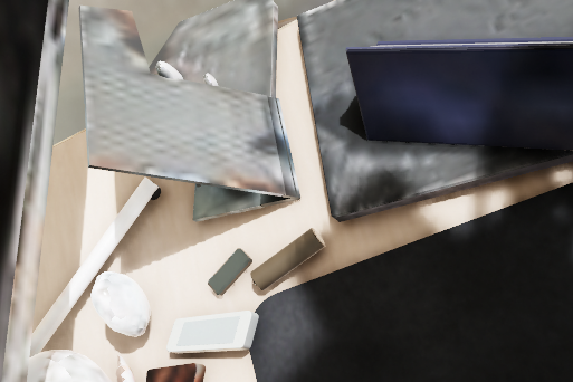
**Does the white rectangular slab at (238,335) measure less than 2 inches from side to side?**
Yes.

